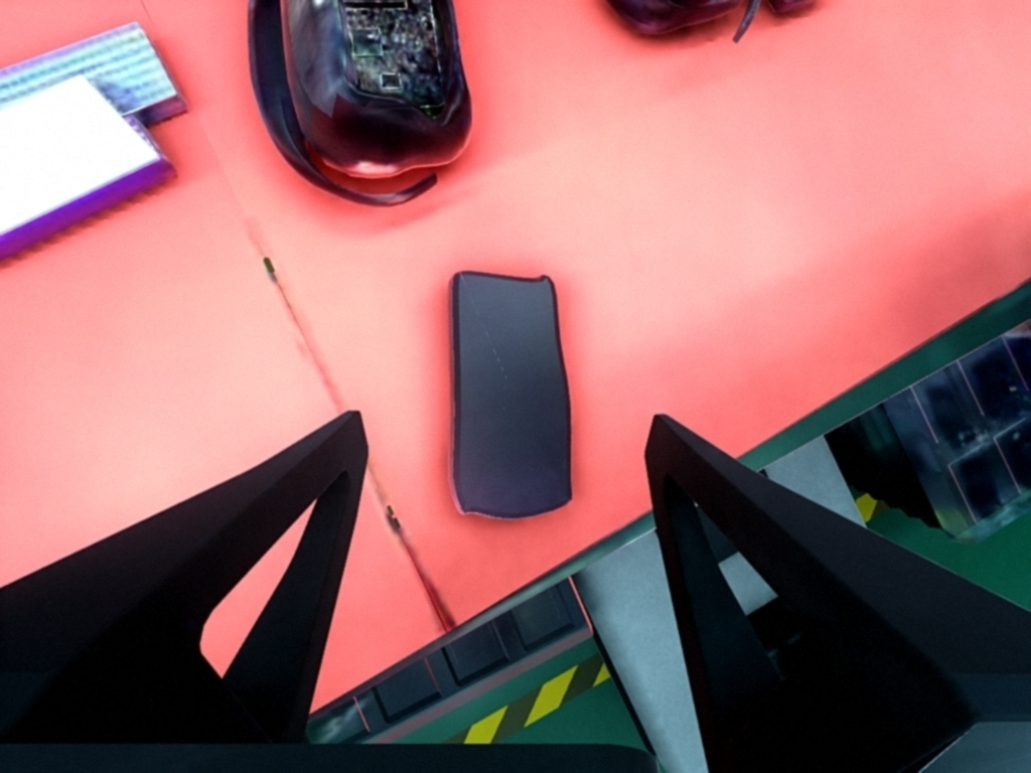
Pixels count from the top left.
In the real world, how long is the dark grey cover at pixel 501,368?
In the real world, the longest dimension of the dark grey cover at pixel 501,368 is about 8.4 centimetres.
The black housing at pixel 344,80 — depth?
The distance from the camera to the black housing at pixel 344,80 is 13.1 centimetres.
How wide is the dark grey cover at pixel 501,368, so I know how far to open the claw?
The width of the dark grey cover at pixel 501,368 is 4.3 centimetres.
